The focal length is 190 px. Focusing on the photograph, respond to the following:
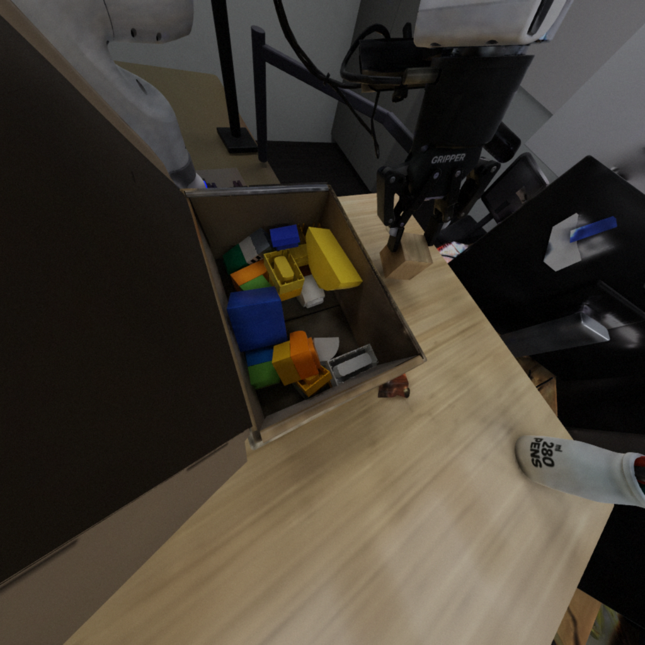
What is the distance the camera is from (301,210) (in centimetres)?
24.2

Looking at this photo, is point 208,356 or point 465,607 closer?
point 208,356

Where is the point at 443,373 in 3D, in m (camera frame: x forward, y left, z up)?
(0.303, -0.194, -0.081)

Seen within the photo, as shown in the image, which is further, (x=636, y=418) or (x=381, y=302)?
(x=636, y=418)

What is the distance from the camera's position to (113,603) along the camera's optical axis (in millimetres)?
148

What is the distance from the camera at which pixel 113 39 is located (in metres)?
0.249

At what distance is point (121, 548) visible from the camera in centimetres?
5.1

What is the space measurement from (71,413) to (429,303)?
404mm

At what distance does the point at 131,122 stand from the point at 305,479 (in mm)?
570

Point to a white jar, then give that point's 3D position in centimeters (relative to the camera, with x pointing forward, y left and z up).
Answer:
(572, 467), at (22.7, -30.0, -17.4)

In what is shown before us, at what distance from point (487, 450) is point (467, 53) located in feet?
1.413

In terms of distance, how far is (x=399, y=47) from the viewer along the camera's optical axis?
183 millimetres

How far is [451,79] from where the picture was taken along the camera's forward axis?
152 millimetres

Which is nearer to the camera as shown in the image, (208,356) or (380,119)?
(208,356)

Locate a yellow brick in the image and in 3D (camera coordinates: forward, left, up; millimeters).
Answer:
(288, 276), at (221, 40, 54)

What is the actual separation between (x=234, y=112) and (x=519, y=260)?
0.951 m

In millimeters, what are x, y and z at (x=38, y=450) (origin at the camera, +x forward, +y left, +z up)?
(44, 66, -30)

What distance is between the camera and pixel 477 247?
0.460 metres

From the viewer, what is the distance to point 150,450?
65 millimetres
